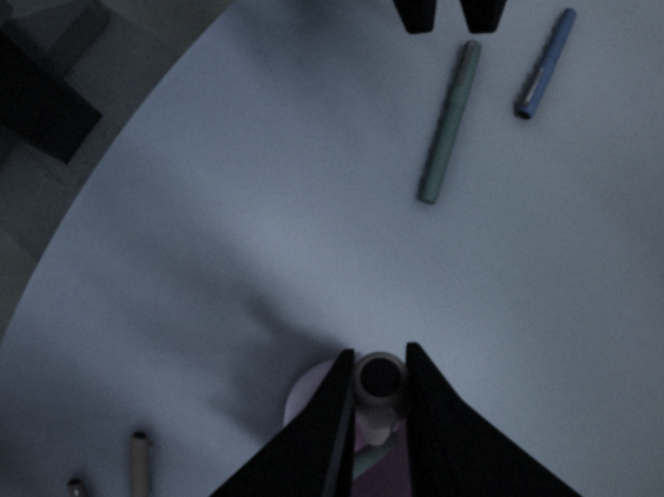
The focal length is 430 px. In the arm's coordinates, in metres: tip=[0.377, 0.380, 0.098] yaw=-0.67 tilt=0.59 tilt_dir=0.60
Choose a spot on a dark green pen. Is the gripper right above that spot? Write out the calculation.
Dark green pen: pixel (439, 150)
Going straight down, the gripper lands at: (326, 309)
Error right in the picture ~ 0.076 m
Error up in the picture ~ 0.110 m
Picture right, in the arm's axes = (cos(yaw), sin(yaw)) = (cos(-0.67), sin(-0.67)) = (0.784, -0.621)
Picture up, in the arm's axes = (-sin(yaw), cos(yaw)) = (0.621, 0.784)
Move = error right * picture right + error up * picture up = 0.076 * (0.784, -0.621) + 0.110 * (0.621, 0.784) = (0.128, 0.039) m
Goal = tip + move = (0.377, 0.380) + (0.128, 0.039) = (0.505, 0.419) m
Distance to move = sqrt(0.128**2 + 0.039**2) = 0.134 m
Lined up (within 0.02 m)? 0.134 >= 0.02, so no
